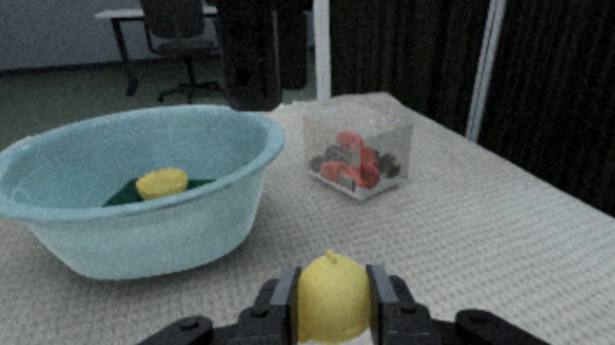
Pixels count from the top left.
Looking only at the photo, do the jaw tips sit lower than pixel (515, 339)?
No.
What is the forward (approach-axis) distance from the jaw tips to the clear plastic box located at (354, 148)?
I'd say 269 millimeters.
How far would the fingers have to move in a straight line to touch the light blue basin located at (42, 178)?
Around 359 millimeters, I'd say.
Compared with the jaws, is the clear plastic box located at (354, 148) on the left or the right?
Pretty sure it's right.
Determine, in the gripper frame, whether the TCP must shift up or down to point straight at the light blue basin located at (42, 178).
You'd move up.
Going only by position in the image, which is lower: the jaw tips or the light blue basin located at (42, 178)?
The jaw tips are lower in the image.
